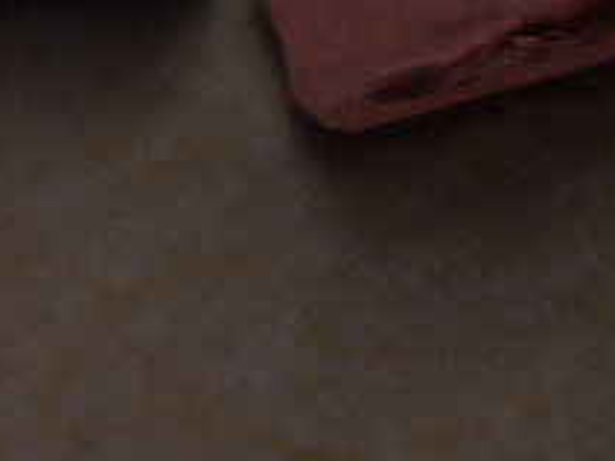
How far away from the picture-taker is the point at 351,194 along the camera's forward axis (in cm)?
120.7

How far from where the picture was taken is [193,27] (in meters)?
1.303

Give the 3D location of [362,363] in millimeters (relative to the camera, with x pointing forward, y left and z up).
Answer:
(1134, -29, -69)

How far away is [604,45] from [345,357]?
21.7 centimetres

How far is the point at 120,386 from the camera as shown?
1.143 metres

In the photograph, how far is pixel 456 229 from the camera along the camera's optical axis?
3.879 feet

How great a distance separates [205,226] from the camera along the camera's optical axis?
1205 mm

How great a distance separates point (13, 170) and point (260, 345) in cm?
19.9

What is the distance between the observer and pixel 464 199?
47.02 inches

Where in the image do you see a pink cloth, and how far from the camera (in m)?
(441,36), 1.232 m

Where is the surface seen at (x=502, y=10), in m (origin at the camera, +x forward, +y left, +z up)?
(1.241, -0.112, 0.126)

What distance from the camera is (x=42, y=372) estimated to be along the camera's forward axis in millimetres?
1155

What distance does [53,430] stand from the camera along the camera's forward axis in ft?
3.708
